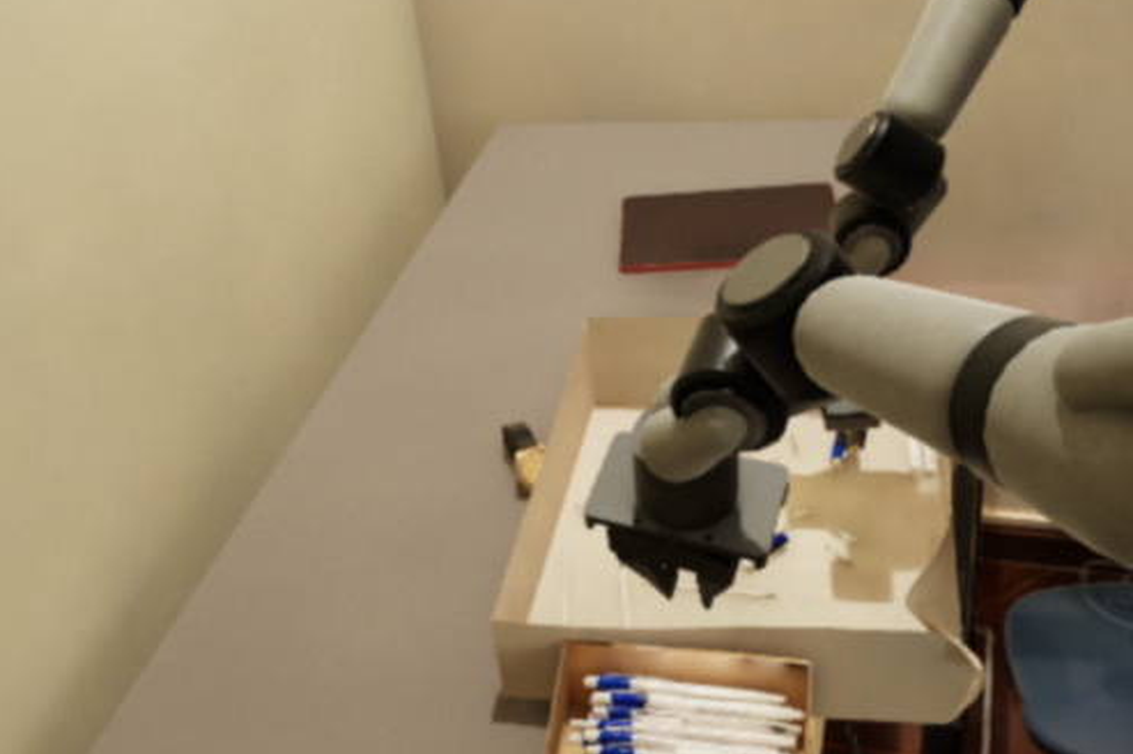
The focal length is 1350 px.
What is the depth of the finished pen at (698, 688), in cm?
93.5
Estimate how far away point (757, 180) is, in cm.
167.5
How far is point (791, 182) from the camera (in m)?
1.655
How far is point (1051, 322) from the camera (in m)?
0.468
